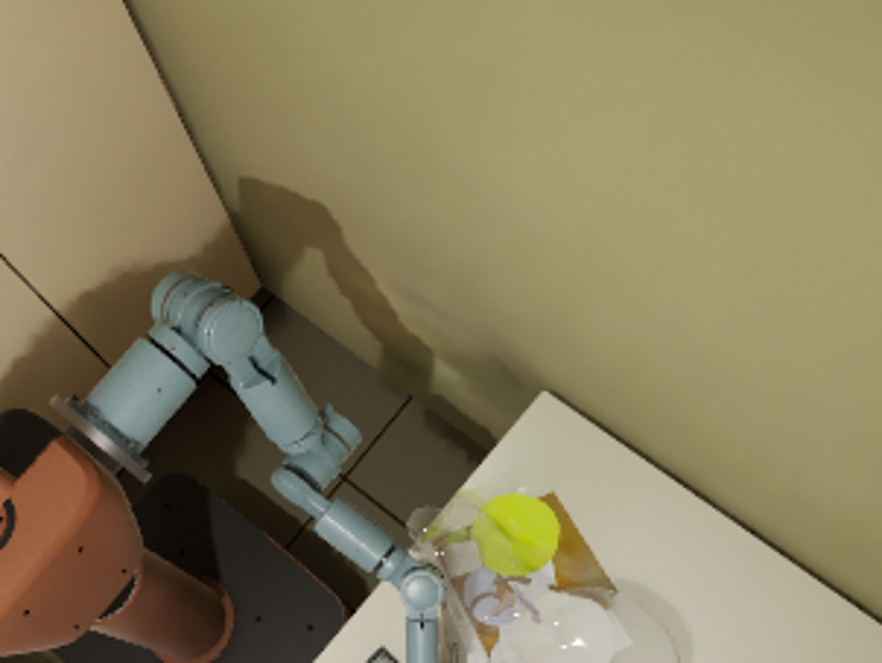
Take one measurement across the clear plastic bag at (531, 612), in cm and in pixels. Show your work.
Actual size ≈ 25.0 cm
Opposite edges: (475, 659), (595, 560)
Apparent size = sqrt((595 - 475)^2 + (659 - 560)^2) = 156 px
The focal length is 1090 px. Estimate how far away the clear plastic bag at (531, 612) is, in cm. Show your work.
Distance = focal length * actual size / apparent size = 1090 * 25.0 / 156 = 174.7 cm
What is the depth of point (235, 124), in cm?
188.0
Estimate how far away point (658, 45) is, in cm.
92.3
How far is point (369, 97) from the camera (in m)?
1.412
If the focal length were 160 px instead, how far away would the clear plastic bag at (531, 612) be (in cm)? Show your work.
Distance = focal length * actual size / apparent size = 160 * 25.0 / 156 = 25.6 cm
